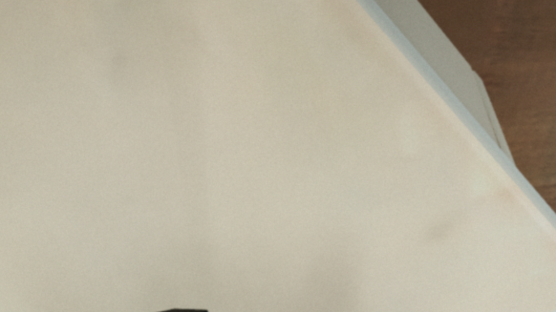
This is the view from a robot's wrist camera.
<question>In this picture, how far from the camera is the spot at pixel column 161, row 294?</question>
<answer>Around 16.8 centimeters.</answer>
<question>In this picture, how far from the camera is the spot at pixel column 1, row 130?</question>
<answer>Around 13.9 centimeters.</answer>
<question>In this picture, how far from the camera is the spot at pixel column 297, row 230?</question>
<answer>Around 15.3 centimeters.</answer>
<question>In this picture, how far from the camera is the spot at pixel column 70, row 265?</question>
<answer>Around 16.3 centimeters.</answer>
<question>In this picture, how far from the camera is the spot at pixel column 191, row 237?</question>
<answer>Around 15.6 centimeters.</answer>
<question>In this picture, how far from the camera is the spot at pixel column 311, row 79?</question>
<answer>Around 12.8 centimeters.</answer>
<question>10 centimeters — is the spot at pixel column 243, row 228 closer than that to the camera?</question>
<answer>Nope.</answer>
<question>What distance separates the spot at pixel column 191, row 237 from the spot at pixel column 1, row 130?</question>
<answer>Around 4.7 centimeters.</answer>
